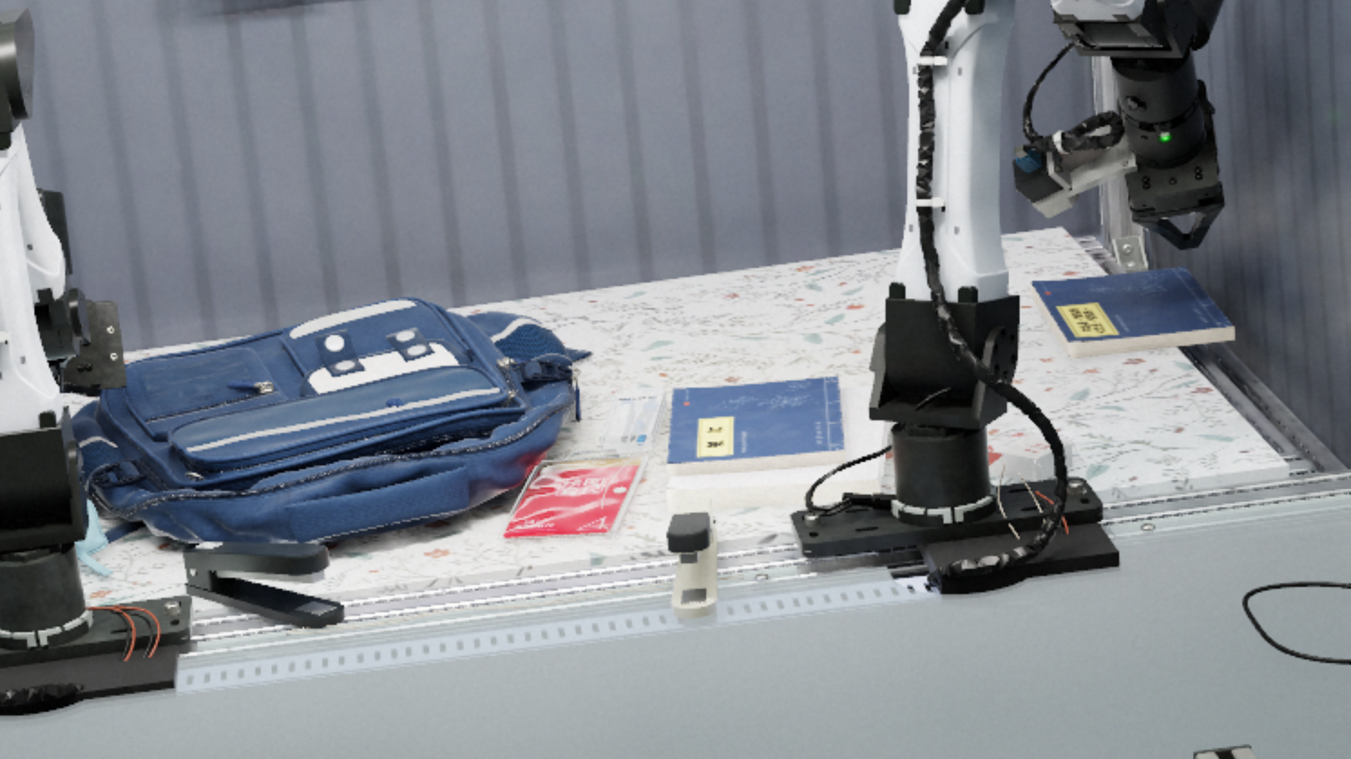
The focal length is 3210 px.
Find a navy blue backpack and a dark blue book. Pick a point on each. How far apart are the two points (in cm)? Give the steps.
Navy blue backpack: pixel (408, 384), depth ≈ 244.7 cm
Dark blue book: pixel (1080, 314), depth ≈ 254.0 cm
Difference across the image ≈ 53.5 cm
Depth difference = 254.0 − 244.7 = 9.3 cm
Total distance = √(difference across the image² + depth difference²) = √(53.5² + 9.3²) = 54.3 cm
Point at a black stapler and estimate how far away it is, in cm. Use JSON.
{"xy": [259, 560], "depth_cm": 214.8}
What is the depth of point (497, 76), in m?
2.827
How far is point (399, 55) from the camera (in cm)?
281.8
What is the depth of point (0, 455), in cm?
209.8
